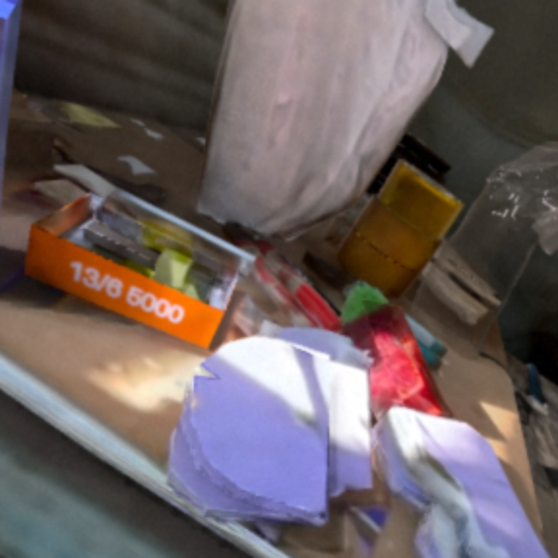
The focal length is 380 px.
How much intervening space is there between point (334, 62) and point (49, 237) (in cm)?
24.1

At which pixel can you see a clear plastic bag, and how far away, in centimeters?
(491, 256), 30.9 centimeters

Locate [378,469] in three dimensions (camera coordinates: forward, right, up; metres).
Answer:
(0.184, 0.055, -0.106)

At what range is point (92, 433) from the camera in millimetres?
143

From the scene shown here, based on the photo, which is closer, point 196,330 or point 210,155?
point 196,330

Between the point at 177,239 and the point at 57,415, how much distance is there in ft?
0.443

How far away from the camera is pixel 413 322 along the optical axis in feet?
1.159

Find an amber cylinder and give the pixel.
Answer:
(394, 252)

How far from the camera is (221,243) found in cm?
26.7

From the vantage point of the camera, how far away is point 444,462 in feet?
0.587

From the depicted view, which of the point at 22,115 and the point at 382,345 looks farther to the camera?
the point at 22,115

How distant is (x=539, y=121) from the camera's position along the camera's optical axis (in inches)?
39.38

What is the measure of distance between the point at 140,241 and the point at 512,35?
1230 millimetres

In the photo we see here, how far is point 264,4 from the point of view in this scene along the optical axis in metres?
0.321

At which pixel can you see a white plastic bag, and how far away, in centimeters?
(312, 140), 35.4 centimeters

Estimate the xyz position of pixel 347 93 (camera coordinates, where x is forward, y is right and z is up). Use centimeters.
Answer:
(34.2, 6.4, 14.2)

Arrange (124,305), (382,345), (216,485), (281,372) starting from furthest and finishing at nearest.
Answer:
(382,345), (124,305), (281,372), (216,485)

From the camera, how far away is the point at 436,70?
0.343 meters

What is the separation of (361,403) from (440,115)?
3.903 feet

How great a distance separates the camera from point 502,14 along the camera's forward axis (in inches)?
41.74
